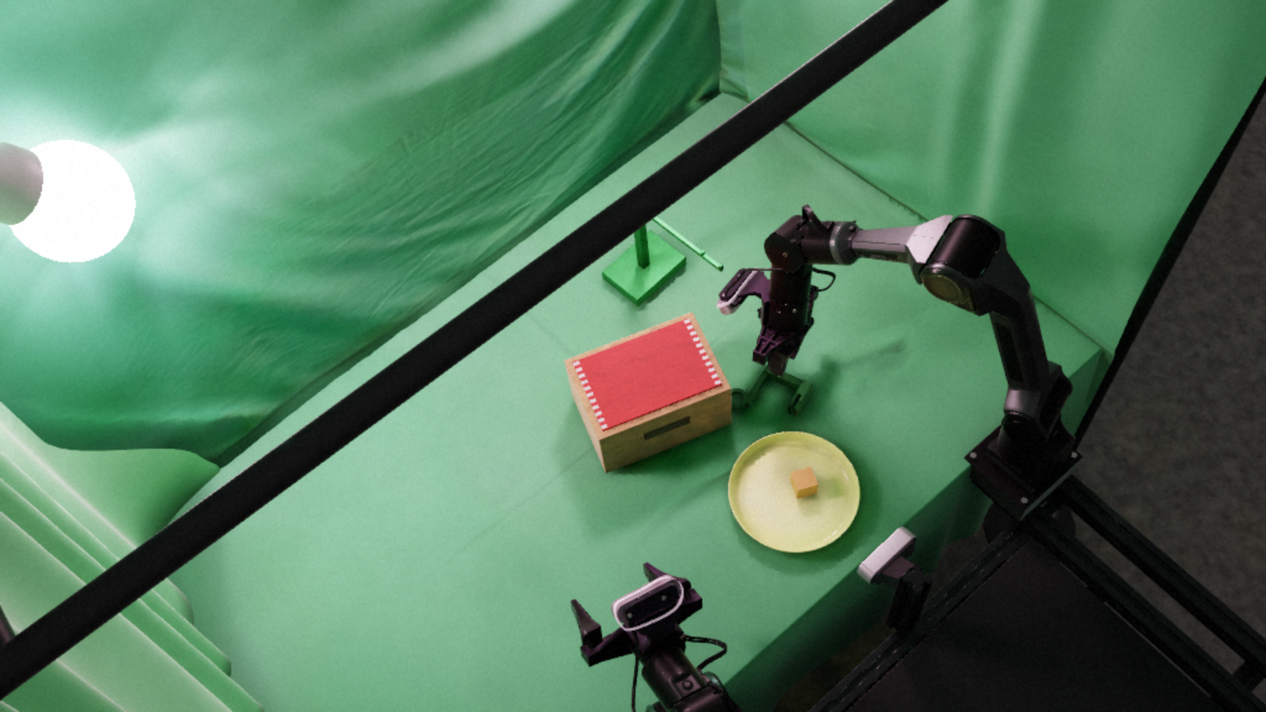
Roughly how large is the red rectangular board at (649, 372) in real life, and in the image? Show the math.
True size ~ 18.0 cm
Opposite edges: (587, 397), (705, 351)
Size in pixels = sqrt((705 - 587)**2 + (397 - 351)**2) = 127 px
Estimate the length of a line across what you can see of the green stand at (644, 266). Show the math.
True size ~ 11.5 cm
Opposite edges: (621, 294), (666, 241)
Size in pixels = sqrt((666 - 621)**2 + (294 - 241)**2) = 70 px
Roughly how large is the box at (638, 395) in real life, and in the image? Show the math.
True size ~ 20.6 cm
Opposite edges: (582, 418), (718, 364)
Size in pixels = sqrt((718 - 582)**2 + (418 - 364)**2) = 146 px
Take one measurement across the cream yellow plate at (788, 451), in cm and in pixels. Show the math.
True size ~ 18.1 cm
Opposite edges: (749, 446), (839, 536)
Size in pixels = sqrt((839 - 749)**2 + (536 - 446)**2) = 127 px
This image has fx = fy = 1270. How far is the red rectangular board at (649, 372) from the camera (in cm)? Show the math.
Distance = focal length * true size / size in pixels = 1270 * 18.0 / 127 = 180.0 cm
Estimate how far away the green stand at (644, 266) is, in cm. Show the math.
Distance = focal length * true size / size in pixels = 1270 * 11.5 / 70 = 208.6 cm
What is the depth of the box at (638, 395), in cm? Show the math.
Distance = focal length * true size / size in pixels = 1270 * 20.6 / 146 = 179.2 cm
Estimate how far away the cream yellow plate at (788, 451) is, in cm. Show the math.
Distance = focal length * true size / size in pixels = 1270 * 18.1 / 127 = 181.0 cm
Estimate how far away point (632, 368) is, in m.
1.799
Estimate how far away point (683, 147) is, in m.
2.136
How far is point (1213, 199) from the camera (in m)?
2.907
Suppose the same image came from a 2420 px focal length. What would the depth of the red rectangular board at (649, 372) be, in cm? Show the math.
Distance = focal length * true size / size in pixels = 2420 * 18.0 / 127 = 343.0 cm
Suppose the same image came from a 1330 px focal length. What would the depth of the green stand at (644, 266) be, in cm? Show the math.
Distance = focal length * true size / size in pixels = 1330 * 11.5 / 70 = 218.5 cm
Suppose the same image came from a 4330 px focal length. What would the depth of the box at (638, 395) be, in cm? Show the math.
Distance = focal length * true size / size in pixels = 4330 * 20.6 / 146 = 610.9 cm
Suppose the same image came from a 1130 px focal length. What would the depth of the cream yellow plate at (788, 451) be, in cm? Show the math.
Distance = focal length * true size / size in pixels = 1130 * 18.1 / 127 = 161.0 cm
